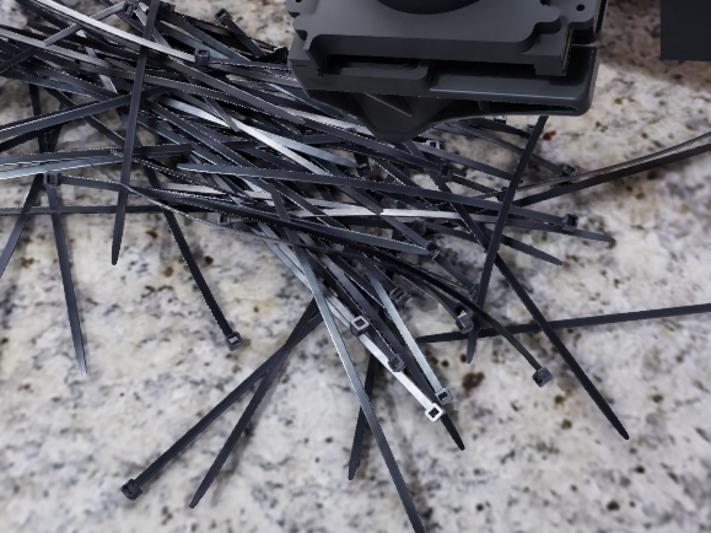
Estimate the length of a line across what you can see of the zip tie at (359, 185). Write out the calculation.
Physical span ≈ 15.6 cm
Edge pixels: (186, 163), (502, 204)
Apparent span = √((502 − 186)² + (204 − 163)²) = 319 px
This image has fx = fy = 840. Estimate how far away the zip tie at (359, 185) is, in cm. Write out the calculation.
Depth = focal length × physical span / apparent span = 840 × 15.6 / 319 = 41.1 cm
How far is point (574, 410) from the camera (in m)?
0.402
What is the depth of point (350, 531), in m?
0.380
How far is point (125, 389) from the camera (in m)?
0.399
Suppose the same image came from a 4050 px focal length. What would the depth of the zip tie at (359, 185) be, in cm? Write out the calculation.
Depth = focal length × physical span / apparent span = 4050 × 15.6 / 319 = 198.1 cm
